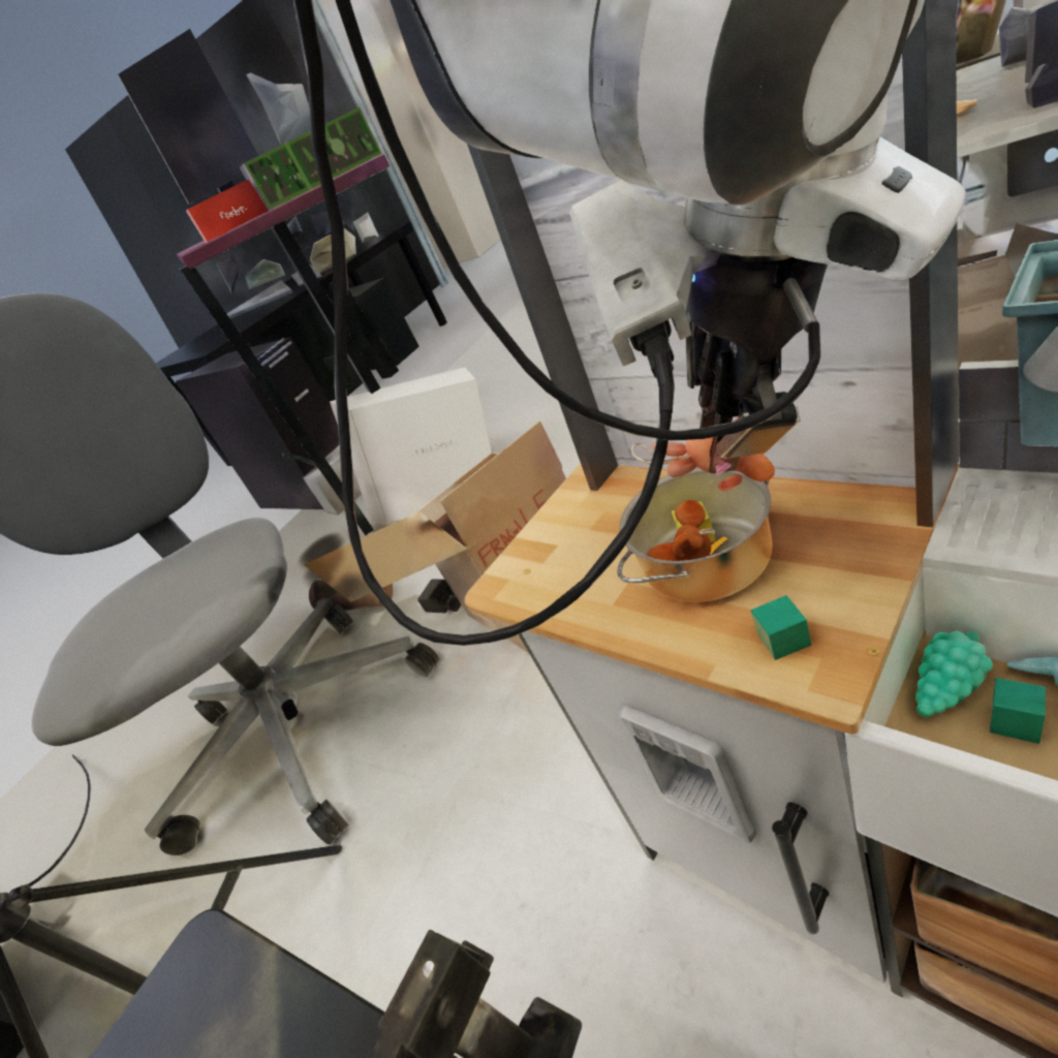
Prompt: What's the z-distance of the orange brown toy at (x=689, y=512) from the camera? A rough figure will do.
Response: ~56 centimetres

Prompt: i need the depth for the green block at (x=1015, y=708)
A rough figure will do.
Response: ~45 centimetres

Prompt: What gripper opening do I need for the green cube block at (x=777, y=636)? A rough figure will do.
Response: ~4 centimetres

